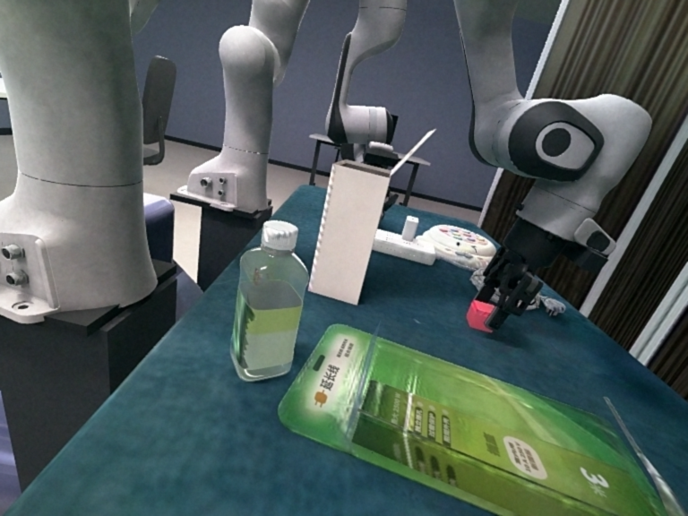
Input: At what distance from the camera does the white power strip at pixel (x=424, y=250) appear? Answer in a sentence.
Output: The camera is 31.0 inches from the white power strip at pixel (x=424, y=250).
Input: Checking: how far is the coiled white power cord at pixel (x=549, y=301) from my camera right now? Answer in a sentence.
Output: The depth is 26.2 inches.
Input: Is distance camera to the clear water bottle at pixel (x=259, y=306) smaller than 20 inches?
Output: Yes
Input: Is the green plastic blister package at pixel (x=530, y=420) more in the foreground than the tall white box at pixel (x=348, y=190)?
Output: Yes
Input: the surface at (x=121, y=449) vs the surface at (x=203, y=363), which is further away
Answer in a sentence.
Output: The more distant is the surface at (x=203, y=363).
Input: which one closer to camera, the surface at (x=497, y=33) or the surface at (x=380, y=477)? Answer in a sentence.
Output: The surface at (x=380, y=477) is the nearer one.
